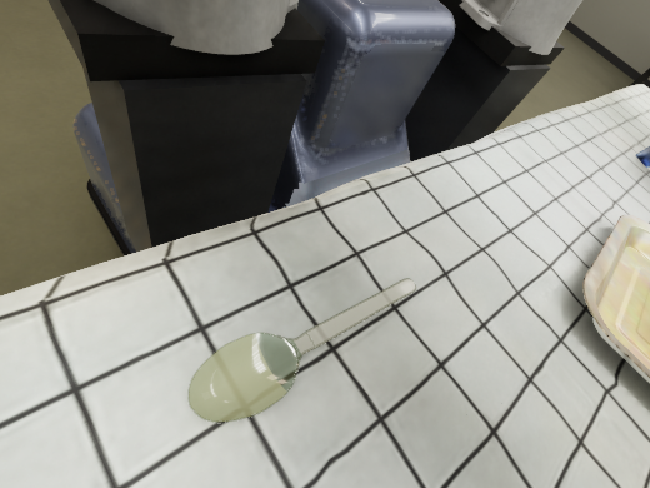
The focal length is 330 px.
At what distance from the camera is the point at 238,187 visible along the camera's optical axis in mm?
344

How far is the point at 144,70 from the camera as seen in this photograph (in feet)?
0.702

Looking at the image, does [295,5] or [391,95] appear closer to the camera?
[295,5]

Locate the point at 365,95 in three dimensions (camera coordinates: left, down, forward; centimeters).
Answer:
(-4.9, -18.1, 41.2)

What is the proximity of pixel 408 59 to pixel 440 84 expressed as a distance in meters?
0.191

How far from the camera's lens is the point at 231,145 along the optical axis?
293mm

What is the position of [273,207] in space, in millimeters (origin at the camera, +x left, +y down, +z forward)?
(83, -58, 524)

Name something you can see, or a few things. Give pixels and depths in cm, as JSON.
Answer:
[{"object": "translucent spoon", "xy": [226, 393], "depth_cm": 12.6}]

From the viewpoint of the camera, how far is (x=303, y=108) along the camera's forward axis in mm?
418

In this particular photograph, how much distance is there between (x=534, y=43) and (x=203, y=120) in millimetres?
488

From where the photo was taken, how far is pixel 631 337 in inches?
9.00

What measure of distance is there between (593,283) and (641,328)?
60 millimetres

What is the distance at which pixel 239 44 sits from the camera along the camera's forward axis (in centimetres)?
22.7

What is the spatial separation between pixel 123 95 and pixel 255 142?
0.114 meters

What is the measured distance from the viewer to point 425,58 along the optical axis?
43.0cm

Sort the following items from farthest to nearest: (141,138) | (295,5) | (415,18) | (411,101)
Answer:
(411,101), (415,18), (295,5), (141,138)

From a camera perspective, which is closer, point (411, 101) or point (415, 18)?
point (415, 18)

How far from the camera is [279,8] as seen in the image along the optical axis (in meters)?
0.246
